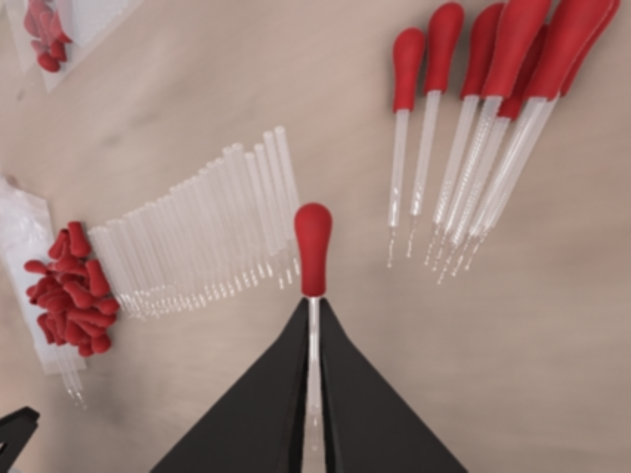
### what is the distance from camera to point (58, 309) minus the distance to the dropper @ (519, 12)
~122 millimeters

### How far is the glass tube @ (203, 235) from me, looking through this camera?
~178 millimeters

### what depth is point (612, 328) at
~115 millimeters

### Report the depth difference of point (24, 318) with respect to point (343, 299).
~147 millimeters

### Range to point (572, 389)?
~122 millimeters

### camera to point (392, 312) distance pls
~146 millimeters

